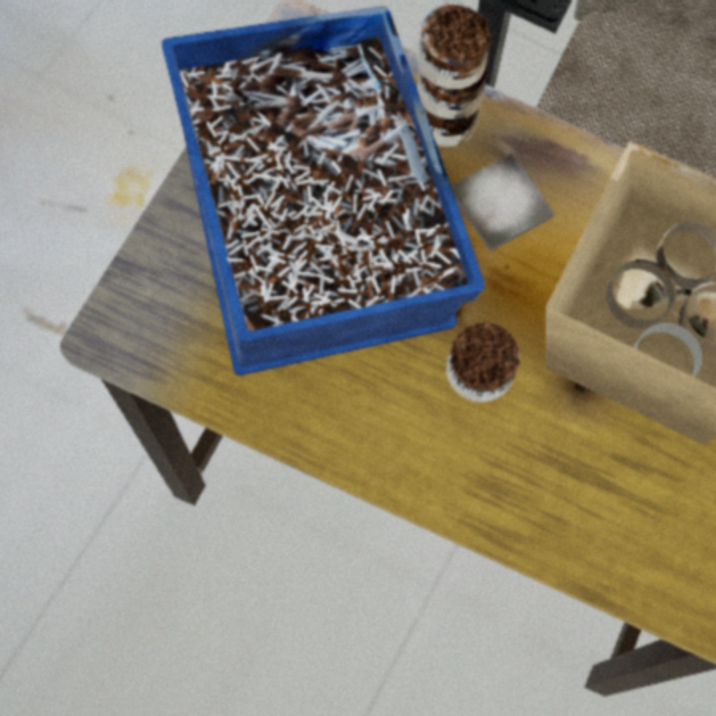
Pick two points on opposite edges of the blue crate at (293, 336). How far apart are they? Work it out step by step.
Physical size ≈ 42.8 cm
Edges: (290, 19), (363, 348)
Apparent size = sqrt((363 - 290)^2 + (348 - 19)^2) = 337 px
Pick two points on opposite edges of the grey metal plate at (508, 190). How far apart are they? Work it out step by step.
Physical size ≈ 10.8 cm
Edges: (483, 168), (520, 235)
Apparent size = sqrt((520 - 483)^2 + (235 - 168)^2) = 77 px
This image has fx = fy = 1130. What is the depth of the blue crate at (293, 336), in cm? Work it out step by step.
Depth = focal length * physical size / apparent size = 1130 * 42.8 / 337 = 143.5 cm
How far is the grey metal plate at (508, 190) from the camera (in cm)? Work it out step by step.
Depth = focal length * physical size / apparent size = 1130 * 10.8 / 77 = 158.5 cm
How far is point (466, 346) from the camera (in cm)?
139.9
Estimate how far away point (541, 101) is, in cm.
202.1
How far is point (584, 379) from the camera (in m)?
1.45
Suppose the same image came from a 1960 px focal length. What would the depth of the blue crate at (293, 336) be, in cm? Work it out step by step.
Depth = focal length * physical size / apparent size = 1960 * 42.8 / 337 = 248.9 cm
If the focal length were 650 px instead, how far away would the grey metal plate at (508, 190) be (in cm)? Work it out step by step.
Depth = focal length * physical size / apparent size = 650 * 10.8 / 77 = 91.2 cm
